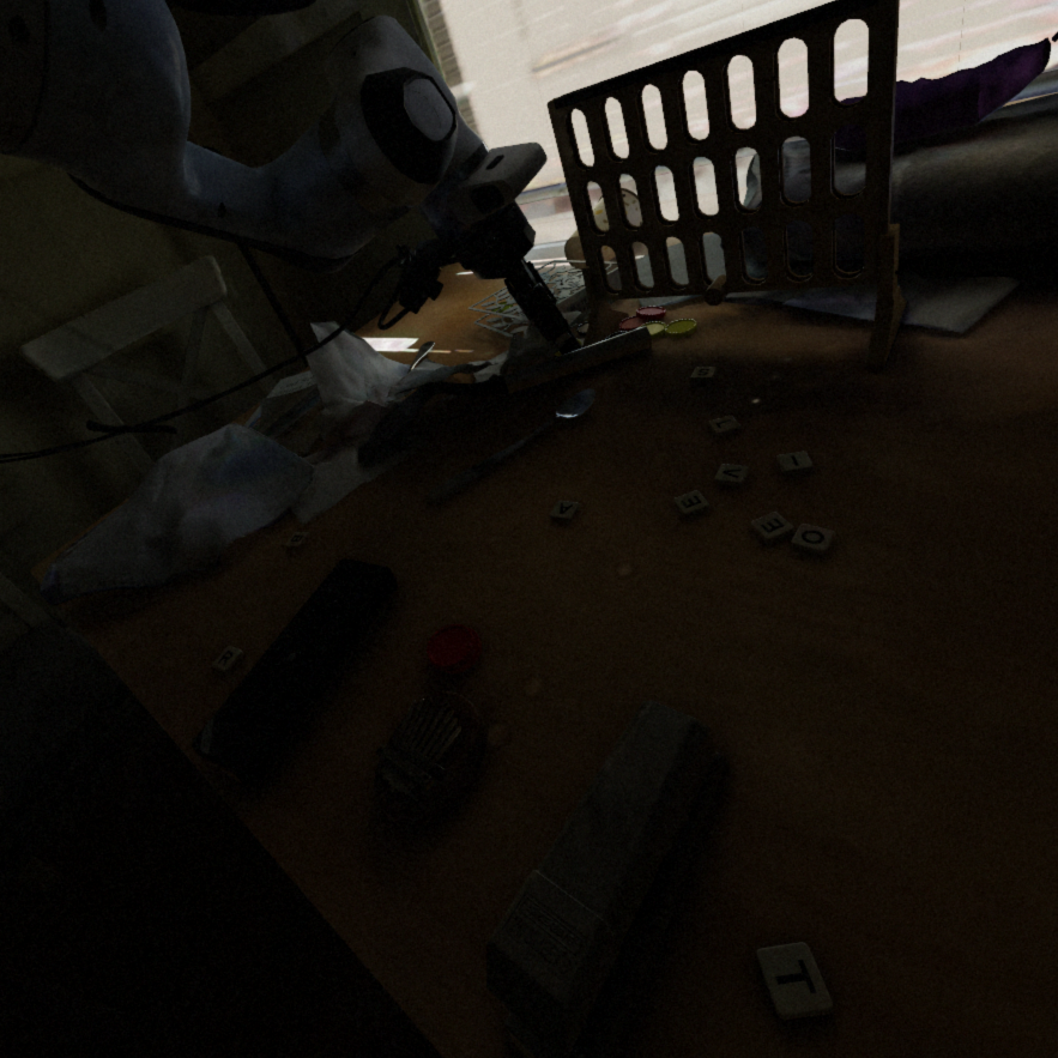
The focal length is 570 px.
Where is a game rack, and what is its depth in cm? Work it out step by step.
Position in the image: (866, 201)
Edges: (565, 180), (892, 173)
Apparent span = √((892 - 565)² + (180 - 173)²) = 327 px
Real span ≈ 25.9 cm
Distance from the camera = focal length · real span / apparent span = 570 · 25.9 / 327 = 45.1 cm
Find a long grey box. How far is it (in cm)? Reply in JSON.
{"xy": [610, 907], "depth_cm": 19.7}
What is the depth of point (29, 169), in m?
1.196
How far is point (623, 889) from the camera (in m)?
0.202
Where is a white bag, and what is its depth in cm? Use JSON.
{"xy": [241, 466], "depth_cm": 63.1}
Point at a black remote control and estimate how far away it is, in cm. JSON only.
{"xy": [247, 725], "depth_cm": 35.4}
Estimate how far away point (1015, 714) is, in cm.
24.5
